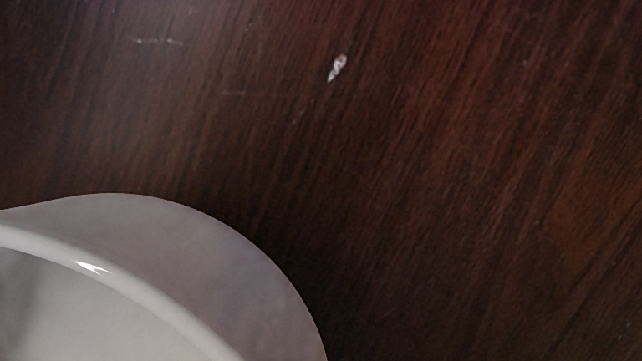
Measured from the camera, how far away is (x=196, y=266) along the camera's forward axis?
79 mm

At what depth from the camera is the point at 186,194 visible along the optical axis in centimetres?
15.8

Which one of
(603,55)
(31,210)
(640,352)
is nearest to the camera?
(31,210)

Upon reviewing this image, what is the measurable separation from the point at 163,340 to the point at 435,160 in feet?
0.332

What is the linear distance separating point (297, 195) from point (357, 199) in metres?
0.020

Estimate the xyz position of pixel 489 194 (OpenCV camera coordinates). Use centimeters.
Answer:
(5.5, 0.5, 15.1)

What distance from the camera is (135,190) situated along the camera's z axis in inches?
6.25

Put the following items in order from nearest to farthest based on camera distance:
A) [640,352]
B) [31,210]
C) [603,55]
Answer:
1. [31,210]
2. [603,55]
3. [640,352]

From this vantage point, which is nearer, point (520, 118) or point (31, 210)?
point (31, 210)

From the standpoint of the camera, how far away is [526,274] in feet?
0.516

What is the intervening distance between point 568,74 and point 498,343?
95 mm

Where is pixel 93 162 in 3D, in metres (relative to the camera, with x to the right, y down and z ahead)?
(-0.078, -0.006, 0.157)

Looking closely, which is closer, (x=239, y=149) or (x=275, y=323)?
(x=275, y=323)

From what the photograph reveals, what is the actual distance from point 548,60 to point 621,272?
0.252ft

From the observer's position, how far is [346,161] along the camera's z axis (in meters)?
0.151

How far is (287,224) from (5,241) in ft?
0.326

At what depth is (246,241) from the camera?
10.5 cm

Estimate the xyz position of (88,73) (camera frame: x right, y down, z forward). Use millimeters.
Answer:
(-76, -35, 149)

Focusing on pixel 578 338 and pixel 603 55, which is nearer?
pixel 603 55

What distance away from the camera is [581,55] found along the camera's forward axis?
0.138 metres

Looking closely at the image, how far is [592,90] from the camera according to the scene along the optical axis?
0.460ft

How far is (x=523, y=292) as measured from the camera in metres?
0.159

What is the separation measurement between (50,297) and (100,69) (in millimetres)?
72
